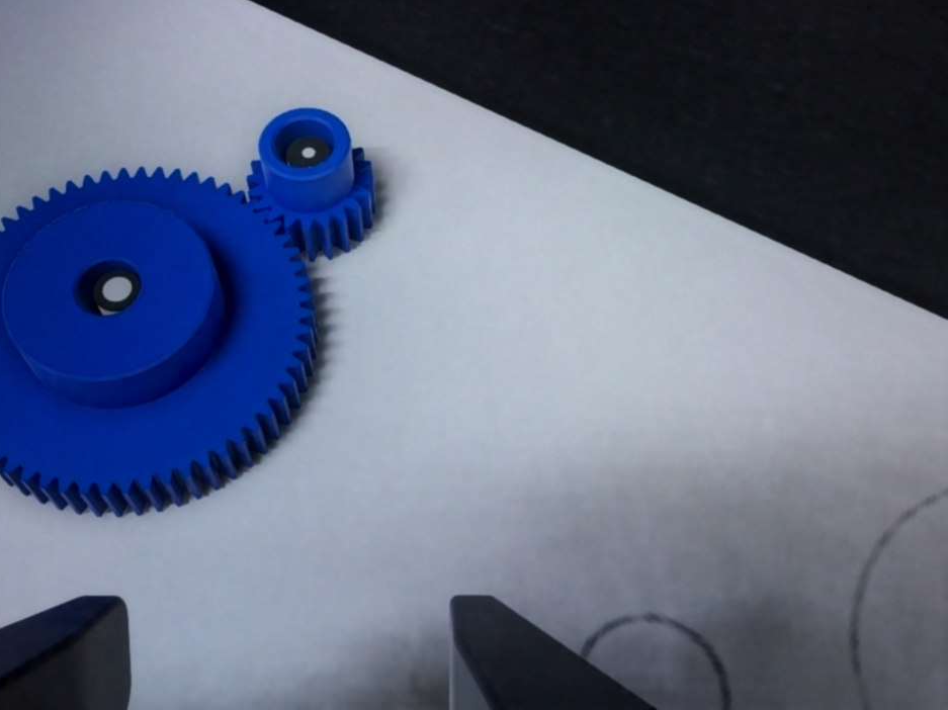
> Tell me the gap between the fingertips and the spot at pixel (14,572).
3.4 in
> fingertips to the spot at pixel (469,330), full move in tool frame pls
Right by 0.8 in, up by 0.5 in, forward by 3.7 in
